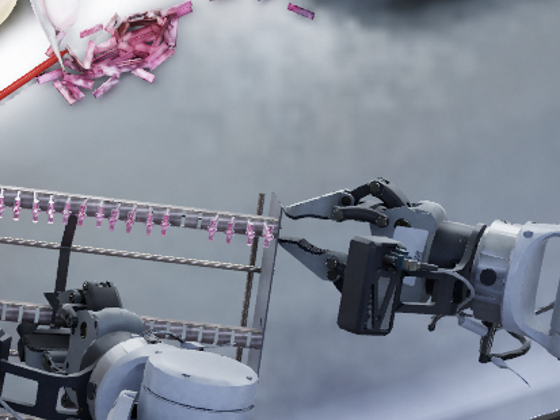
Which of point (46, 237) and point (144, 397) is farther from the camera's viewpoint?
point (46, 237)

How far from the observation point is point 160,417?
1.901 metres

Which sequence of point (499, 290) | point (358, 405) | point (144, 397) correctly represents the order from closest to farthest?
point (144, 397), point (499, 290), point (358, 405)

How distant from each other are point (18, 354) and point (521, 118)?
50.6cm

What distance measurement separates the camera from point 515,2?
8.102ft

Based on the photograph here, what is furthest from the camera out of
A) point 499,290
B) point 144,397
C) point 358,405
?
point 358,405

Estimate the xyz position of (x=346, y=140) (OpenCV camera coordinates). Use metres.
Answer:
(0.056, -0.059, 2.436)

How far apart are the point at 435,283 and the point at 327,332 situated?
0.320 m

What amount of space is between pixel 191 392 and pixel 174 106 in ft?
1.944

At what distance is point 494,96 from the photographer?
244.6 centimetres

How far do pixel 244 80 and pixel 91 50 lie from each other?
0.433ft

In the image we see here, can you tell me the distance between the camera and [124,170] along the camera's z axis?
2.430 metres

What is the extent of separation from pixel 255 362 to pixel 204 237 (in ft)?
0.841

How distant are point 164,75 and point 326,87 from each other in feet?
0.449

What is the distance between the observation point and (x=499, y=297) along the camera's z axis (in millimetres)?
2098

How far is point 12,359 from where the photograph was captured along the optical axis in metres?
2.385

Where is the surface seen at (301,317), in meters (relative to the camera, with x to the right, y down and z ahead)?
(0.018, 0.089, 2.394)

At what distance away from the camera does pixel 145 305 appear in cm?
239.7

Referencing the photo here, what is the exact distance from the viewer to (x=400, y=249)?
6.689 ft

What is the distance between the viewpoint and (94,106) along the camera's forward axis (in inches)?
96.27

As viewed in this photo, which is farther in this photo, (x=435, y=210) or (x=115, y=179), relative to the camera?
(x=115, y=179)

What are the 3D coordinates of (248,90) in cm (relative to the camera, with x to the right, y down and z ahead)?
(-2.6, -10.1, 244.9)

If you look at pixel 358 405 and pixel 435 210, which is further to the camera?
pixel 358 405
